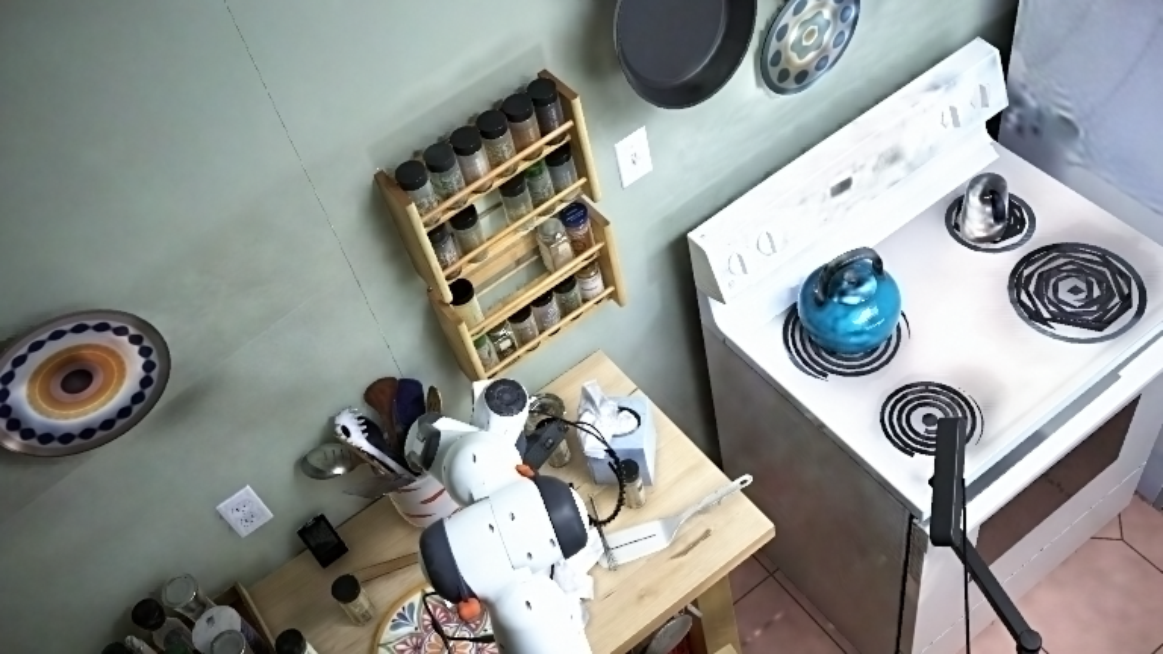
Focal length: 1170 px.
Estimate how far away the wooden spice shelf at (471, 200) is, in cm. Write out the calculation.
Physical span ~ 33.9 cm
Edge pixels: (403, 243), (585, 130)
Span in pixels = sqrt((585 - 403)**2 + (243 - 130)**2) = 214 px
Depth = focal length * physical span / span in pixels = 1170 * 33.9 / 214 = 185.3 cm
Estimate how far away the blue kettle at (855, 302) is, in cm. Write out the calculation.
Physical span ~ 19.6 cm
Edge pixels: (804, 328), (896, 282)
Span in pixels = sqrt((896 - 804)**2 + (328 - 282)**2) = 103 px
Depth = focal length * physical span / span in pixels = 1170 * 19.6 / 103 = 222.6 cm
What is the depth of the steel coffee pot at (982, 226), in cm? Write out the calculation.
Physical span ~ 14.7 cm
Edge pixels: (981, 243), (986, 172)
Span in pixels = sqrt((986 - 981)**2 + (243 - 172)**2) = 71 px
Depth = focal length * physical span / span in pixels = 1170 * 14.7 / 71 = 242.2 cm
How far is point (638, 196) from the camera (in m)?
2.179
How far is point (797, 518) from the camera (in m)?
2.644
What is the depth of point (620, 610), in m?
2.034
